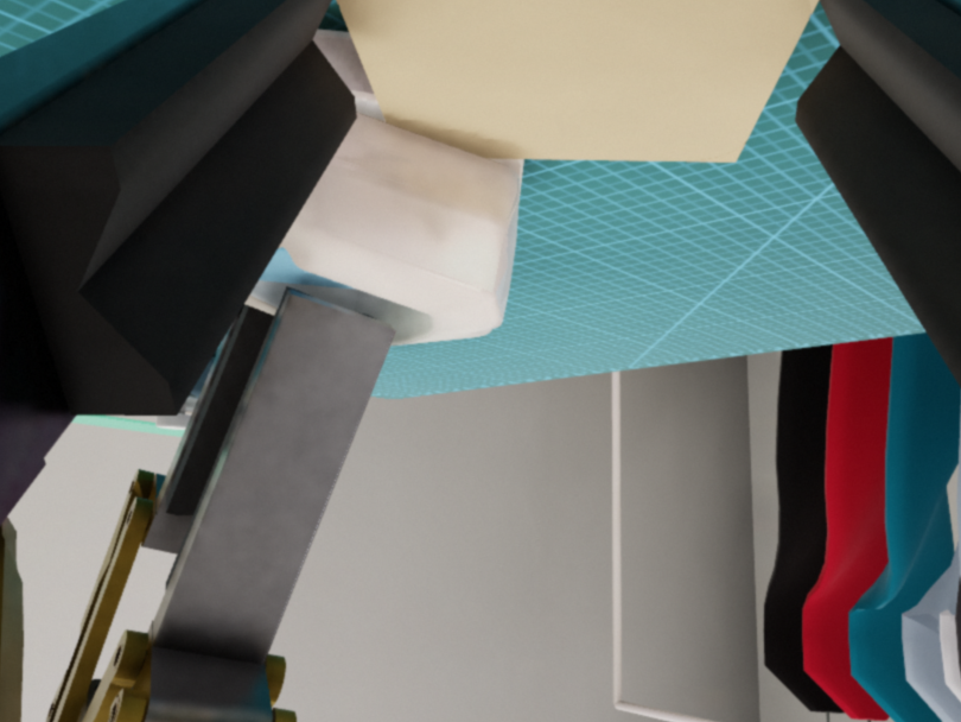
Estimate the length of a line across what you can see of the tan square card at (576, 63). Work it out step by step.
Actual size ≈ 5.9 cm
Endpoints: (359, 59), (784, 68)
Size in pixels = √((784 − 359)² + (68 − 59)²) = 425 px
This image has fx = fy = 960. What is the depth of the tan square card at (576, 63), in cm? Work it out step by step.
Distance = focal length × actual size ÷ size in pixels = 960 × 5.9 ÷ 425 = 13.3 cm
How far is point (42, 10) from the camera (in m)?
0.15
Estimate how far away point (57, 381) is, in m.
0.07
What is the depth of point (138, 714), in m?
0.17
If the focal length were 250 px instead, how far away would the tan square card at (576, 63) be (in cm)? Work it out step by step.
Distance = focal length × actual size ÷ size in pixels = 250 × 5.9 ÷ 425 = 3.5 cm
